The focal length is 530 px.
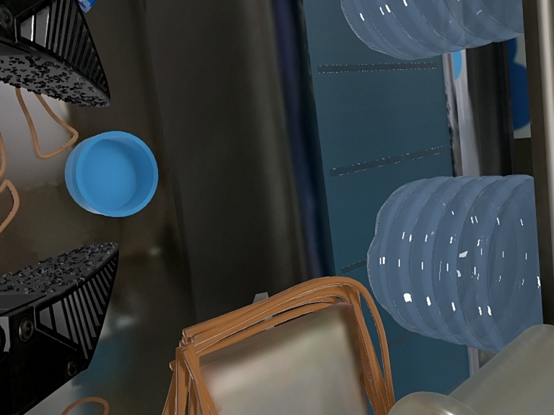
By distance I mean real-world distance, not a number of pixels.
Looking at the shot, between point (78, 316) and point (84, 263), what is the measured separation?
0.080 ft

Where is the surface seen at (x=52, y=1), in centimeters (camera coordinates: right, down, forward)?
(-5.9, -5.4, 14.0)

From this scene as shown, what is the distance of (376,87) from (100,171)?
0.384ft

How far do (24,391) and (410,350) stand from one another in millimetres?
161

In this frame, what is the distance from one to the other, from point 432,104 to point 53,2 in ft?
0.529

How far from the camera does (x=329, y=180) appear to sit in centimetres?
19.7

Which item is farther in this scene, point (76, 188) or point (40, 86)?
point (76, 188)

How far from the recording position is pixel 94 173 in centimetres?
21.6

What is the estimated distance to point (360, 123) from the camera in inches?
8.17

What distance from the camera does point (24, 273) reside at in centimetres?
16.2

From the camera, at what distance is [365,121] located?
0.687 ft

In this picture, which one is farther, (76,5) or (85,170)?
(85,170)

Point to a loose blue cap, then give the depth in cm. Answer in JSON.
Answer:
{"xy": [98, 178], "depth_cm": 21.7}

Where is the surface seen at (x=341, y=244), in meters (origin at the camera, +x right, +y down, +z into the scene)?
(0.025, 0.014, 0.202)

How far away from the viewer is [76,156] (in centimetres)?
20.2

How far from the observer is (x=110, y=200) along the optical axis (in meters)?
0.221

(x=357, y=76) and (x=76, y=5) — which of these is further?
(x=357, y=76)

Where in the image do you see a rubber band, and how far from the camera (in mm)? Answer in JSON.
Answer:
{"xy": [15, 196], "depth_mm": 197}

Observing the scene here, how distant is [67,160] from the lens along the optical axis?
0.685 feet
